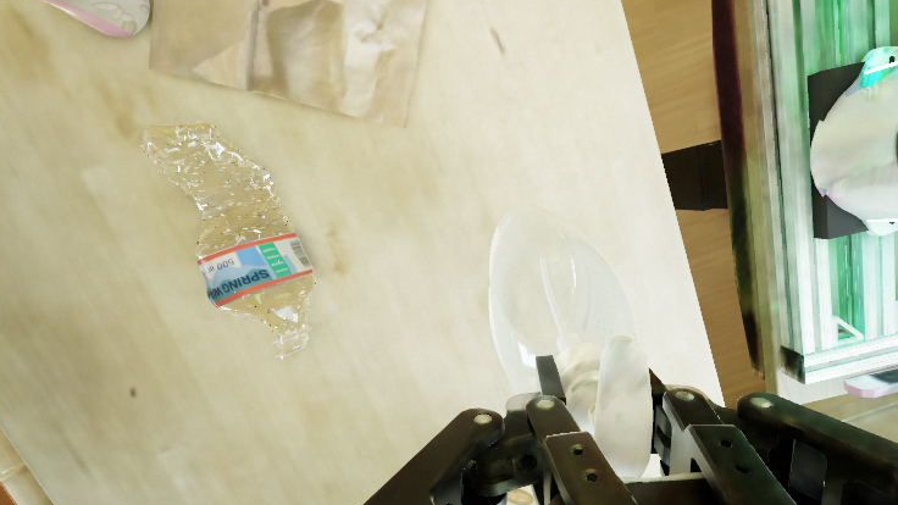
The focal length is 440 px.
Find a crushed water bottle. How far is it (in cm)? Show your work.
Location: (260, 253)
Endpoints: (187, 123), (292, 352)
Span in the image = sqrt((292 - 187)**2 + (352 - 123)**2) = 252 px
Real span ~ 18.3 cm
Distance from the camera = focal length * real span / span in the image = 440 * 18.3 / 252 = 32.0 cm
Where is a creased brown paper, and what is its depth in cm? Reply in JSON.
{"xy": [333, 6], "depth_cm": 34.1}
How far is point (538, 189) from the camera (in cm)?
38.6
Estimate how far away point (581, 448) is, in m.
0.098
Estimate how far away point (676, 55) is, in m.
1.194
